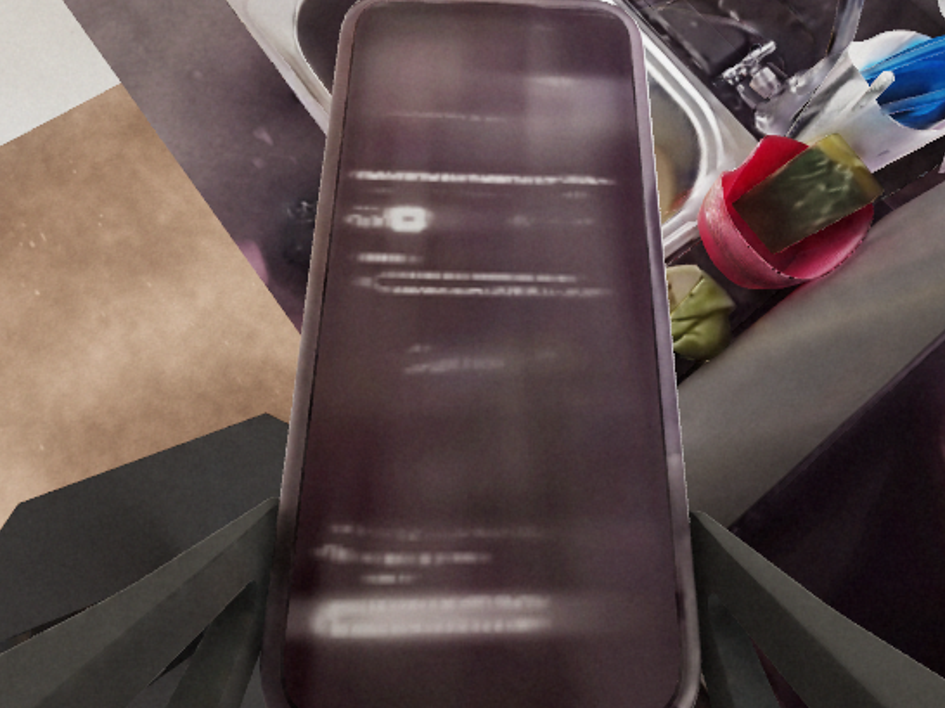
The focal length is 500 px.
depth from camera for the green sponge at (814, 177)
No need to be exact. -> 17 inches
The green sponge at (814, 177) less wide than 5 inches? (yes/no) -> Yes
